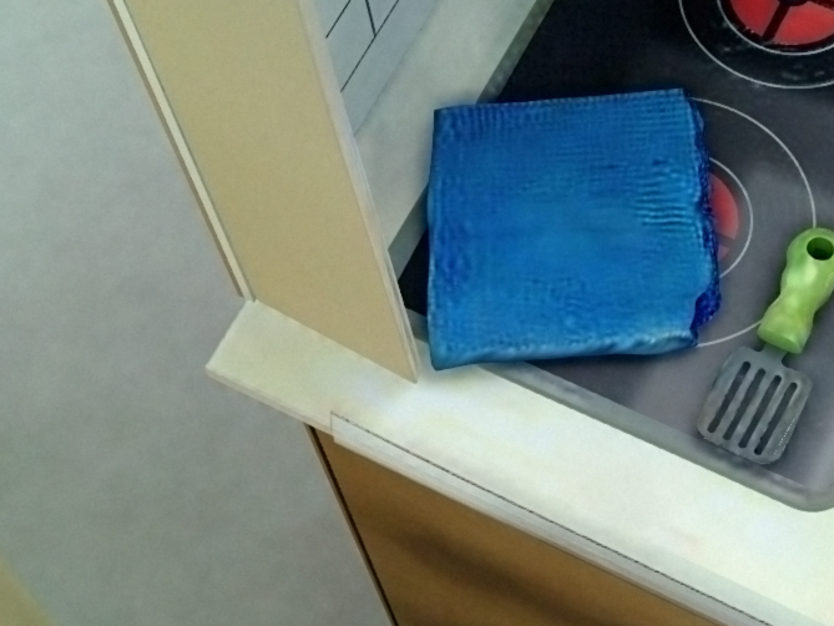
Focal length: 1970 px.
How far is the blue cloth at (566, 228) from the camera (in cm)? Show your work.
Physical size ~ 10.7 cm
Edges: (429, 239), (714, 217)
Size in the image = sqrt((714 - 429)**2 + (239 - 217)**2) = 286 px
Depth = focal length * physical size / size in the image = 1970 * 10.7 / 286 = 73.7 cm
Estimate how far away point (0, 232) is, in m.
1.53
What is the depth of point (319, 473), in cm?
144.1
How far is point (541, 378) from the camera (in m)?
0.72
